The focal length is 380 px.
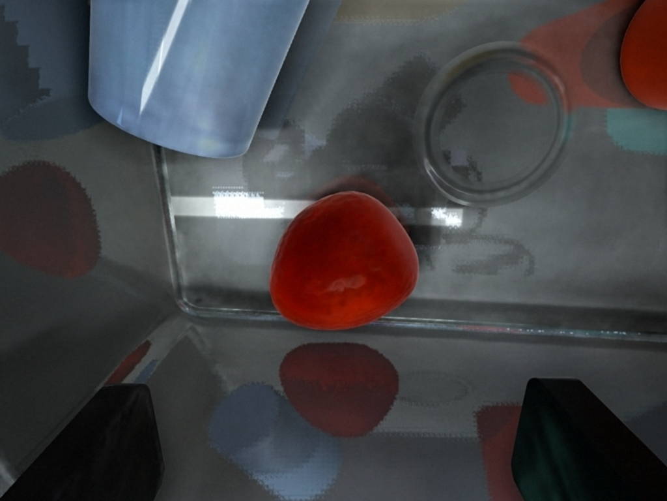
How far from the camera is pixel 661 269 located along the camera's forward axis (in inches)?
4.89

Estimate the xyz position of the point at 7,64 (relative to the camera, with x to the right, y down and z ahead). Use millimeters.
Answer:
(-65, -37, 76)

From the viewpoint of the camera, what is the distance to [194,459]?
0.095m

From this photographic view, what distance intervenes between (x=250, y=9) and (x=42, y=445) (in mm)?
108

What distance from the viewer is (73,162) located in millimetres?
93

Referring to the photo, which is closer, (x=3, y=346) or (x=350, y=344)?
(x=3, y=346)

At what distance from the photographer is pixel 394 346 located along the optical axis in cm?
12.9

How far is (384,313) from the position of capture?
11.1 centimetres

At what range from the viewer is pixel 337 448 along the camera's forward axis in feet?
0.320

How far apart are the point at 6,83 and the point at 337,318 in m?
0.088

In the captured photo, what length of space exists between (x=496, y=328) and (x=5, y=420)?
140 millimetres

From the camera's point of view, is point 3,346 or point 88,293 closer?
point 3,346

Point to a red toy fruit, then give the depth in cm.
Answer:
[366, 259], 9.4 cm

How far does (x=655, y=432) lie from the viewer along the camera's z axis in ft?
0.334

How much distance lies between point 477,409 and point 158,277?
0.108 meters

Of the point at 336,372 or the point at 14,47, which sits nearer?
the point at 14,47

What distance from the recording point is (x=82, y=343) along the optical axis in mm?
100

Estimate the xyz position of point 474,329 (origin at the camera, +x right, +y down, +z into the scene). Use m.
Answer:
(0.051, 0.028, 0.136)
